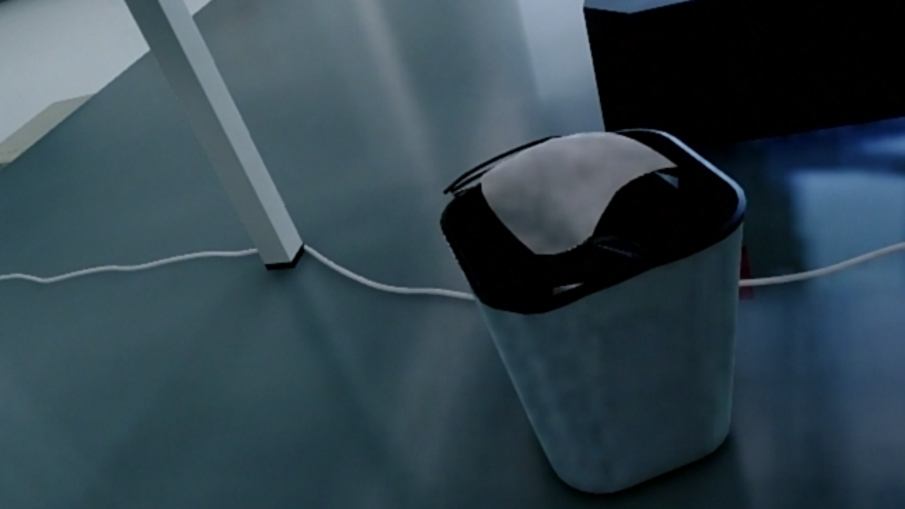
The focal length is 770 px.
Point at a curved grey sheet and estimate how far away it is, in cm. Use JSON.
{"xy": [537, 182], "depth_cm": 66.3}
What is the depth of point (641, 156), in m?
0.667
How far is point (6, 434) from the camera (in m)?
1.100
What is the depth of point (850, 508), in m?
0.639
